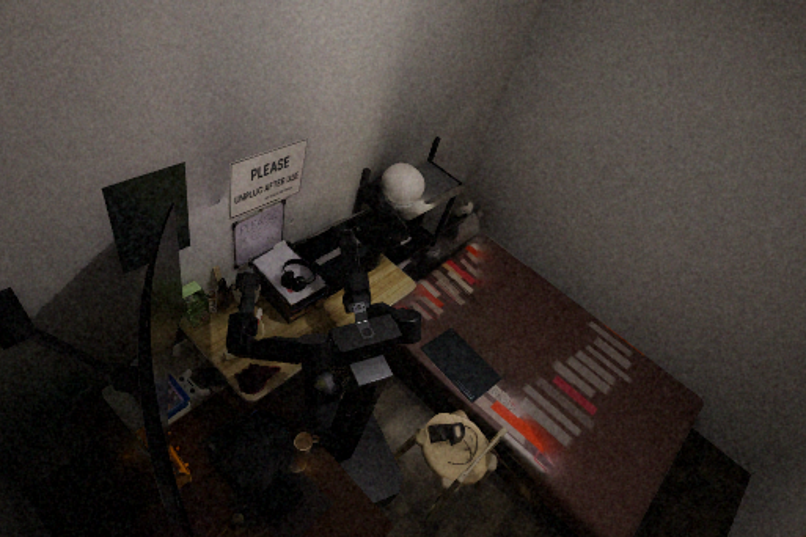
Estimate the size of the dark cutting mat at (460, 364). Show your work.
Physical size ≈ 44.8 cm
Edges: (435, 337), (486, 391)
Size in pixels = √((486 - 435)² + (391 - 337)²) = 74 px
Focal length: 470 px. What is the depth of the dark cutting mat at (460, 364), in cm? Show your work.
Depth = focal length · physical size / size in pixels = 470 · 44.8 / 74 = 284.5 cm
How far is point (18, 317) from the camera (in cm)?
160.6
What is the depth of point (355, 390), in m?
1.834
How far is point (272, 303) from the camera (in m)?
2.408
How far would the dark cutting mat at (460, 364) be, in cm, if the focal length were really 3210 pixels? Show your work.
Depth = focal length · physical size / size in pixels = 3210 · 44.8 / 74 = 1943.4 cm
